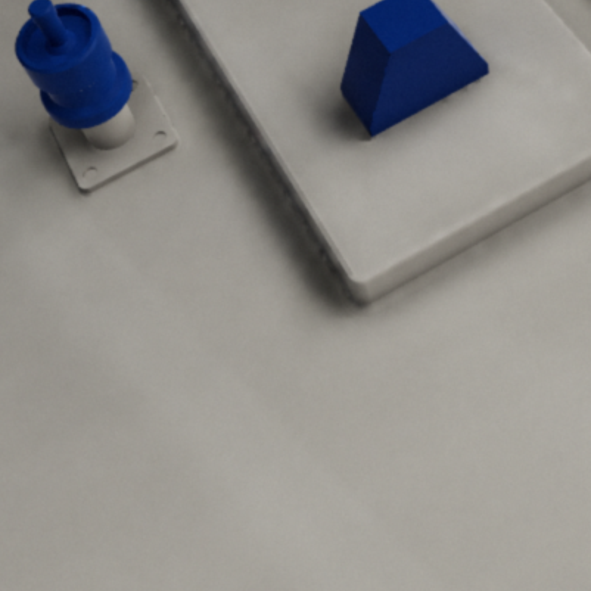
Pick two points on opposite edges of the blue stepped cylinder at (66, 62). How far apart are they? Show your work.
Actual size ≈ 1.3 cm
Endpoints: (32, 81), (108, 40)
Apparent size = √((108 - 32)² + (81 - 40)²) = 86 px
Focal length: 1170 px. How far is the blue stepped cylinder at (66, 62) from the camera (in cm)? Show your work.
Depth = focal length · actual size / apparent size = 1170 · 1.3 / 86 = 17.7 cm
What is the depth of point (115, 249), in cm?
18.2
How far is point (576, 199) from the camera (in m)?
0.174
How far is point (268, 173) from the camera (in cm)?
18.5
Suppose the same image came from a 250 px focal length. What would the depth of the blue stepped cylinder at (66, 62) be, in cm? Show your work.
Depth = focal length · actual size / apparent size = 250 · 1.3 / 86 = 3.8 cm
